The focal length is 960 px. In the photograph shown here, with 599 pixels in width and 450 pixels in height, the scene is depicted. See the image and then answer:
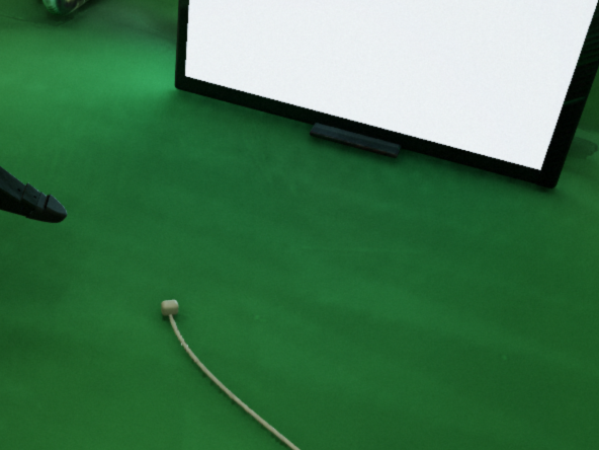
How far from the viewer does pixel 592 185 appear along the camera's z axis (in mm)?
596

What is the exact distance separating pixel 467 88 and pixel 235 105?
15.0 cm

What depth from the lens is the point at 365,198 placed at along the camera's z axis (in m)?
0.557

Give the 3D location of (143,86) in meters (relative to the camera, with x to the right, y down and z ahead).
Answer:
(-0.101, -0.089, 0.627)

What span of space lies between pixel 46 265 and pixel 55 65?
0.203m

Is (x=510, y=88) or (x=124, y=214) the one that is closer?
(x=124, y=214)

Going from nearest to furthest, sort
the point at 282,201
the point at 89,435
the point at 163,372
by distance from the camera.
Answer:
the point at 89,435
the point at 163,372
the point at 282,201

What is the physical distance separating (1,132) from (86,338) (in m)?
0.181

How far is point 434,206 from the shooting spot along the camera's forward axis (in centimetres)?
55.9

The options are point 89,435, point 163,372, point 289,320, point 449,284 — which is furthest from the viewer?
point 449,284

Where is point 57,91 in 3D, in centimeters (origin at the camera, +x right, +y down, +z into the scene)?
(-15.3, -8.4, 61.0)

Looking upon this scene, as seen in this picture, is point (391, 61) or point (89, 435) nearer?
point (89, 435)

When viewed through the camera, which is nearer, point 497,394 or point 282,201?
point 497,394

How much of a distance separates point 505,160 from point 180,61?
0.210 meters

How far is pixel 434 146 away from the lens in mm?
590

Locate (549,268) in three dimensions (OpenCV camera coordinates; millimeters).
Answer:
(136, 23, 526)

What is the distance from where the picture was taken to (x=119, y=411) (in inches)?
16.12

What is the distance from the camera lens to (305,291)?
0.486 metres

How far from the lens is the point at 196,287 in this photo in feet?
1.571

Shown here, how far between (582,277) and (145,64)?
31.6 centimetres

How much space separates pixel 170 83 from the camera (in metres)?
0.634

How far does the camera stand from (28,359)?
427mm

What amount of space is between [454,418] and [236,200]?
0.183 metres
